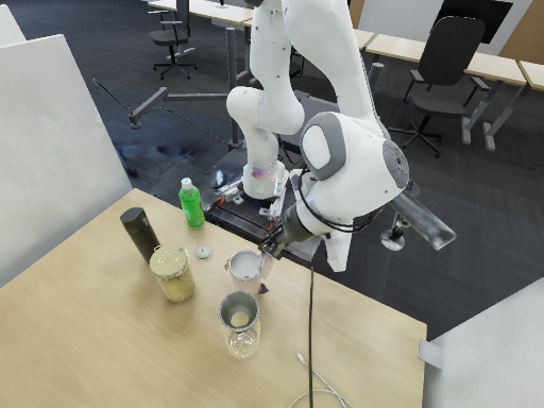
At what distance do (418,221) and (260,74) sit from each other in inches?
21.03

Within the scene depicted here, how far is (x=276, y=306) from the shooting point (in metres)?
0.767

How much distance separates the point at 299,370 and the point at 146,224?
56.3cm

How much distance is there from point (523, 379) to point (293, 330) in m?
0.472

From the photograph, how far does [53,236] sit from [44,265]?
0.102 m

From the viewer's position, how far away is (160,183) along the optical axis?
2.168 metres

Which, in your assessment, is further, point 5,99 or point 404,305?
point 404,305

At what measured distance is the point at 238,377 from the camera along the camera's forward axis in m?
0.639

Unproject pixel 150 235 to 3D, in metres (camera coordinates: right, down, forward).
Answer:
(-0.355, 0.092, 0.742)

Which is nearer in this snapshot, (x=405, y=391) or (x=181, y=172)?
(x=405, y=391)

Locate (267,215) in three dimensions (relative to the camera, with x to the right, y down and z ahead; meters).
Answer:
(-0.019, 0.044, 1.000)

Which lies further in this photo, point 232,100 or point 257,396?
point 232,100

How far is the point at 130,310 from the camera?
731 mm

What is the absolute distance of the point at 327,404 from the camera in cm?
61.4

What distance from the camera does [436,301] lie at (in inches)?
63.22

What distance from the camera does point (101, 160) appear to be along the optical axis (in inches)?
35.99

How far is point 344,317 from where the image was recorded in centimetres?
75.8
